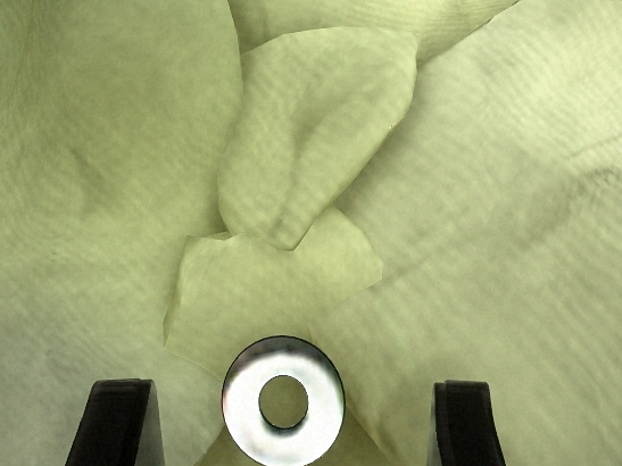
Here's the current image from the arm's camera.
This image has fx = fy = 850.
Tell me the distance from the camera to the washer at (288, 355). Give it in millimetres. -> 140 mm
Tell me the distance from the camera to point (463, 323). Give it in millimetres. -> 147 mm
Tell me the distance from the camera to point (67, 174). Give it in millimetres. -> 149 mm
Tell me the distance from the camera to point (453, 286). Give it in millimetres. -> 150 mm
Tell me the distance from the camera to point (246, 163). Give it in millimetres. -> 157 mm
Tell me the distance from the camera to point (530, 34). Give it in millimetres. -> 159 mm
